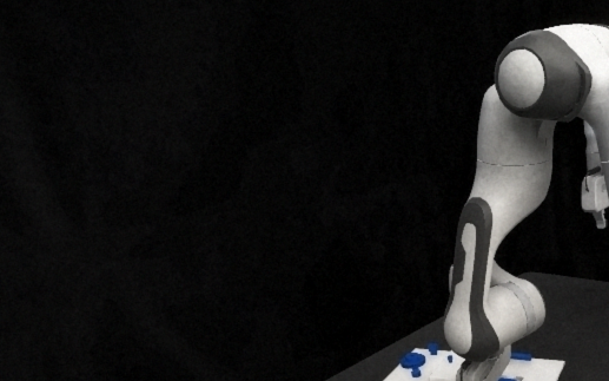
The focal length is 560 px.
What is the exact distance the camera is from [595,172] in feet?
3.698

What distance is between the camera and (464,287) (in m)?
0.797

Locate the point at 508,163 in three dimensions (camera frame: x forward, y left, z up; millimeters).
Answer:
(752, -282, 40)

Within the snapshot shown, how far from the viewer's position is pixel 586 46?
24.95 inches

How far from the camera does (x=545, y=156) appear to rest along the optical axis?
75.1 cm

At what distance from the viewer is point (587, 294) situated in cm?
149.6

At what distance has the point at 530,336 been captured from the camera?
4.317ft

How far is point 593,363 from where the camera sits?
3.671 ft

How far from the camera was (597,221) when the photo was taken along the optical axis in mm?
1151

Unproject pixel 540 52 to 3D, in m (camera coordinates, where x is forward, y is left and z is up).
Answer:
(0.620, -0.267, 0.158)

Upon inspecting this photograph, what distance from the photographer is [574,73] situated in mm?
610

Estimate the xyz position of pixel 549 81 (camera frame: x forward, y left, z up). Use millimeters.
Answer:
(616, -278, 125)
